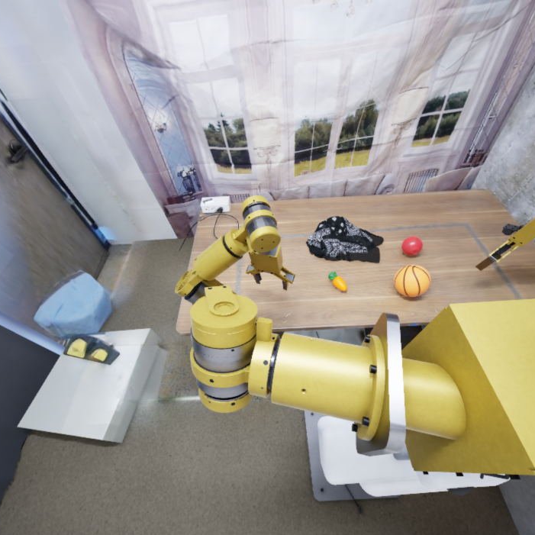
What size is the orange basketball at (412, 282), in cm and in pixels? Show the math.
True span ≈ 11.3 cm
Opposite edges: (412, 265), (412, 296)
Apparent span = 296 - 265 = 31 px
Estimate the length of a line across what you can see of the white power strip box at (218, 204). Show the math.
True span ≈ 14.5 cm
Opposite edges: (200, 205), (230, 204)
Apparent span = √((230 - 200)² + (205 - 204)²) = 30 px
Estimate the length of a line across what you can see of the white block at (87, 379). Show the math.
True span ≈ 54.8 cm
Opposite edges: (54, 366), (138, 399)
Apparent span = √((138 - 54)² + (399 - 366)²) = 90 px
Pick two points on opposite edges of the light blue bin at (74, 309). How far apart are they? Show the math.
True span ≈ 46.6 cm
Opposite edges: (56, 336), (95, 280)
Apparent span = √((95 - 56)² + (336 - 280)²) = 68 px
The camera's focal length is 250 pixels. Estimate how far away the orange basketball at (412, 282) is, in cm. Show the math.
Distance = focal length × true span / apparent span = 250 × 11.3 / 31 = 91.1 cm
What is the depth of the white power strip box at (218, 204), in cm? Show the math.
Distance = focal length × true span / apparent span = 250 × 14.5 / 30 = 120.8 cm
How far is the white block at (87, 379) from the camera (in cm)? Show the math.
Distance = focal length × true span / apparent span = 250 × 54.8 / 90 = 152.2 cm
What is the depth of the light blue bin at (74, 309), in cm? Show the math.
Distance = focal length × true span / apparent span = 250 × 46.6 / 68 = 171.3 cm
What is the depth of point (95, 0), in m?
0.71
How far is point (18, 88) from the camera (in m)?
1.46
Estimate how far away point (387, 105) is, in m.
0.99
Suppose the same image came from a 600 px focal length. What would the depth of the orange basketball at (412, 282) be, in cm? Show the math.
Distance = focal length × true span / apparent span = 600 × 11.3 / 31 = 218.7 cm
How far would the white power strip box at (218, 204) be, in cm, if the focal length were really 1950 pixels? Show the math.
Distance = focal length × true span / apparent span = 1950 × 14.5 / 30 = 942.5 cm
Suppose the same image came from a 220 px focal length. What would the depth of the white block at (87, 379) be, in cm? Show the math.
Distance = focal length × true span / apparent span = 220 × 54.8 / 90 = 134.0 cm
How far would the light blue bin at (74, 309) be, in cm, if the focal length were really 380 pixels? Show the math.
Distance = focal length × true span / apparent span = 380 × 46.6 / 68 = 260.4 cm
